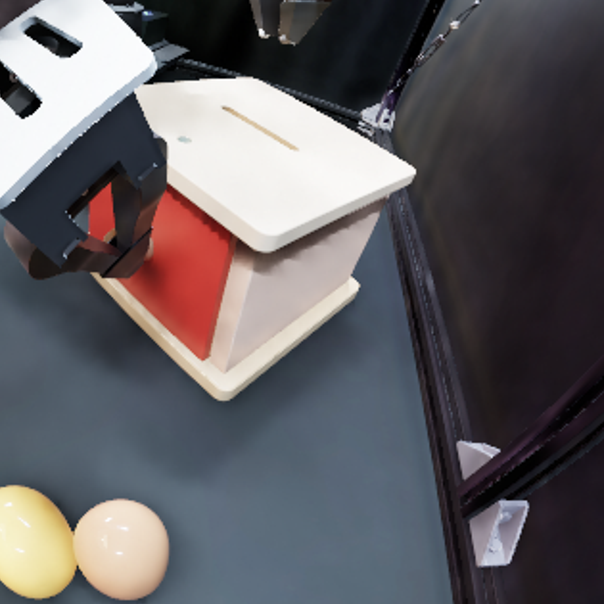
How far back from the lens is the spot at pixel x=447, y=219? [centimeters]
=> roughly 36.3 centimetres
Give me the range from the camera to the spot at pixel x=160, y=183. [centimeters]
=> roughly 13.1 centimetres
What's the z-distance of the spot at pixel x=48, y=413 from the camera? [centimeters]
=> roughly 19.0 centimetres
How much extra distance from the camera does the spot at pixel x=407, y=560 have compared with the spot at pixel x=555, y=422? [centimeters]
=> roughly 3.1 centimetres
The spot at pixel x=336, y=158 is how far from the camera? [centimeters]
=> roughly 23.2 centimetres
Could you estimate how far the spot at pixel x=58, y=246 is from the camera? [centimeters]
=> roughly 8.1 centimetres
